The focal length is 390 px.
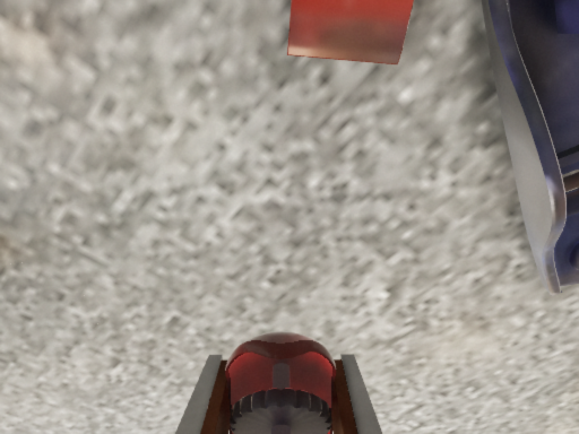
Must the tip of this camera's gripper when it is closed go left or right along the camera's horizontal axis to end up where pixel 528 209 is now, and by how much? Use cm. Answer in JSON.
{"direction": "right", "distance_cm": 8.2}

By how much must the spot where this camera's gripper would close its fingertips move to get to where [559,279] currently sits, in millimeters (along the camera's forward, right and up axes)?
(43, 109, 22)

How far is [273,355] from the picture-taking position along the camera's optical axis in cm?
8.5

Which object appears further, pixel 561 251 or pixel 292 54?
pixel 561 251

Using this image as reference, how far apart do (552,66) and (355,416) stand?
105mm

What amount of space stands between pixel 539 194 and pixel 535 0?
5.2cm

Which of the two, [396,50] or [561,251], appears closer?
[396,50]

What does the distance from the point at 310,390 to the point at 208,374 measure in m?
0.029

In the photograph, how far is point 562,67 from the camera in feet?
0.352

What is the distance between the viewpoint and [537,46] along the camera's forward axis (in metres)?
0.104

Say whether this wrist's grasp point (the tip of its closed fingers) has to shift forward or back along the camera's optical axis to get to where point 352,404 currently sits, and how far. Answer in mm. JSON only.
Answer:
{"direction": "back", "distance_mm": 20}

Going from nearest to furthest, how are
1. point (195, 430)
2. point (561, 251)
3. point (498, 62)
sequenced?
1. point (195, 430)
2. point (498, 62)
3. point (561, 251)

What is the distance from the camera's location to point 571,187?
0.356 feet

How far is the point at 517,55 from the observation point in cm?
9.9

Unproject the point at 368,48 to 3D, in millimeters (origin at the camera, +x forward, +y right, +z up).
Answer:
(106, 21, 46)

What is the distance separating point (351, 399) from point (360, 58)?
8.9 cm

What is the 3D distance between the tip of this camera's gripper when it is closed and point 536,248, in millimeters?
102

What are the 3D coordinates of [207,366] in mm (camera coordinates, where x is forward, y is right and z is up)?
(106, -22, -40)

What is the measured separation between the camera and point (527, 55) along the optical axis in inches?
4.16

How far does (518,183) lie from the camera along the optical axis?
13.0 cm

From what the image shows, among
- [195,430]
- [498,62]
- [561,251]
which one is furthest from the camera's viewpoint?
[561,251]

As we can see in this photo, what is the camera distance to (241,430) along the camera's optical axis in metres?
0.096

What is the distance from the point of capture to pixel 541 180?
0.356ft

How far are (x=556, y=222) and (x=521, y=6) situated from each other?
59 millimetres

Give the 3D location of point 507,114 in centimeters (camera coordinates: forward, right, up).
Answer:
(11.3, 6.3, 3.0)
